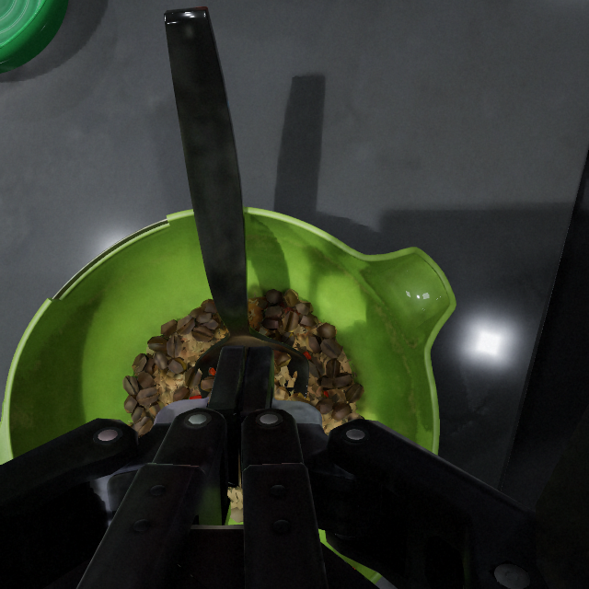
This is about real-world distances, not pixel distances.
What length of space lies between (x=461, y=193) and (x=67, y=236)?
225mm

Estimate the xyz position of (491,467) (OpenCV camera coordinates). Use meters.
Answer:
(0.108, 0.095, 0.368)

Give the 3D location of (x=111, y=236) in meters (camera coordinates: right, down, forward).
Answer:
(-0.104, -0.033, 0.381)

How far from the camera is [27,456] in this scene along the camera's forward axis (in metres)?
0.13

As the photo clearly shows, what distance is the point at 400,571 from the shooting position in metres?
0.13

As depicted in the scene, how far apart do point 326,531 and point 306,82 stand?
29.2cm

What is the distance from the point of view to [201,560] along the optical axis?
0.11m

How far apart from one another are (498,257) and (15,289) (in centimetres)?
27.4

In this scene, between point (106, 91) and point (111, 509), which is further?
point (106, 91)

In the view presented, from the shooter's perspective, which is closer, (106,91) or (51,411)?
(51,411)

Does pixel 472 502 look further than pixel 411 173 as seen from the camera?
No

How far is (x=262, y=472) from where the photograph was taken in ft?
0.39

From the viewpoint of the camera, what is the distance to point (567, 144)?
0.37 m

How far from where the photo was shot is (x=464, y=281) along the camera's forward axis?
14.66 inches

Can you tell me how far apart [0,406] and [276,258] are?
18.2cm

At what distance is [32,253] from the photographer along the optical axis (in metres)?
0.38

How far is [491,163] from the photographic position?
14.75 inches
